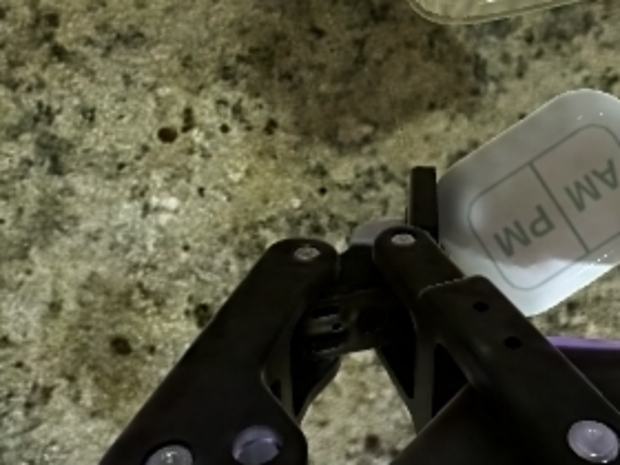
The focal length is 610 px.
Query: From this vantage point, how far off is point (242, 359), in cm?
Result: 9.2 cm.
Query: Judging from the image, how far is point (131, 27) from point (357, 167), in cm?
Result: 9.9 cm.
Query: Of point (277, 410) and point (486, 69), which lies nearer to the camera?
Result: Point (277, 410).
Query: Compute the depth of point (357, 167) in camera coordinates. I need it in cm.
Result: 23.0 cm.
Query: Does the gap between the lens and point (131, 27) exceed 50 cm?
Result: No.
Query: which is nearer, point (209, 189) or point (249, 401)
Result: Point (249, 401).
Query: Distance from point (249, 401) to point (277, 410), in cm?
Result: 0.4 cm.
